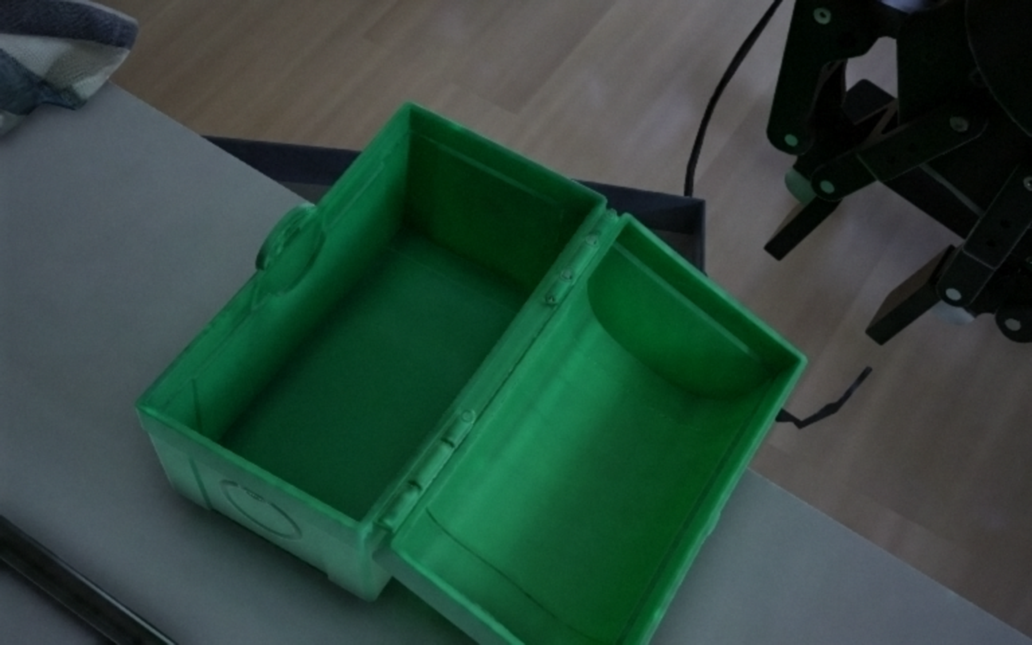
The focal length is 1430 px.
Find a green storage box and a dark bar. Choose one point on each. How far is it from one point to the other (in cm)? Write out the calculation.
Green storage box: pixel (575, 421), depth ≈ 45.6 cm
Dark bar: pixel (81, 598), depth ≈ 41.8 cm
Offset in the image plane ≈ 15.4 cm
Depth offset = 45.6 - 41.8 = 3.8 cm
Distance = sqrt(offset in the image plane^2 + depth offset^2) = sqrt(15.4^2 + 3.8^2) = 15.9 cm
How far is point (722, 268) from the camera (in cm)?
127.3
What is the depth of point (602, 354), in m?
0.470
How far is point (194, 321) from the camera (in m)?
0.486
